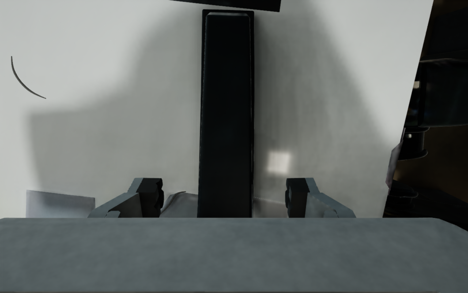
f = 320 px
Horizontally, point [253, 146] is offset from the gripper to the right.
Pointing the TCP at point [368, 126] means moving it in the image up.
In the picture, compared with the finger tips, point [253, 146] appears higher.
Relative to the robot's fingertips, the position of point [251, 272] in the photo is lower.
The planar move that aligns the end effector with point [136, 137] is 6 cm to the left and 1 cm up.
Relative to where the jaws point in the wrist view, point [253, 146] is 1 cm up.
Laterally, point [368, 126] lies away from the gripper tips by 10 cm to the right.
